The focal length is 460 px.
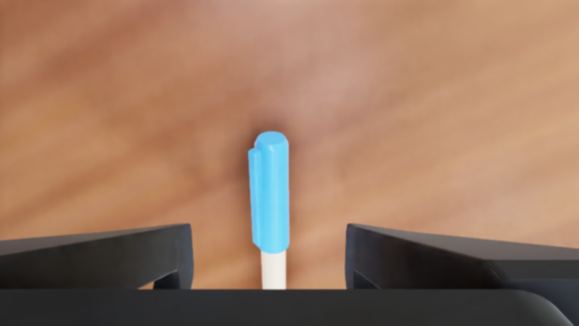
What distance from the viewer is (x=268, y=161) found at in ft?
0.392

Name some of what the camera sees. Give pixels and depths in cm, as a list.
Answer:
- blue capped pen (264, 230): 13.2 cm

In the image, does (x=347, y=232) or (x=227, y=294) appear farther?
(x=347, y=232)

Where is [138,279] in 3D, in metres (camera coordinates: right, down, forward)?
(-0.026, 0.020, 0.079)

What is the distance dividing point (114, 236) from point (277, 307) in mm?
43

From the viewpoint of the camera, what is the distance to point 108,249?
67 mm

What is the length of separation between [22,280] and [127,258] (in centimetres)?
2.7

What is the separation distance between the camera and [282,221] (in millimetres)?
131

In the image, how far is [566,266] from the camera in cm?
4.0

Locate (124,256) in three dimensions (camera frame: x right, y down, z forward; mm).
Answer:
(-26, 15, 73)

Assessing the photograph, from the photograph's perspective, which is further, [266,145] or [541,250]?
[266,145]

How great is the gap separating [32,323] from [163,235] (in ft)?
0.188

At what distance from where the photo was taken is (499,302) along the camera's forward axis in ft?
0.116

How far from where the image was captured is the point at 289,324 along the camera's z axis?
34 millimetres

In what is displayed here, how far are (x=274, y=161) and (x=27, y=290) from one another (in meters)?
0.085

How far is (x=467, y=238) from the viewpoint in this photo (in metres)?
0.066

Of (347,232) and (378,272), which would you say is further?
(347,232)

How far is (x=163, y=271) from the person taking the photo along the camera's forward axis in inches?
3.63
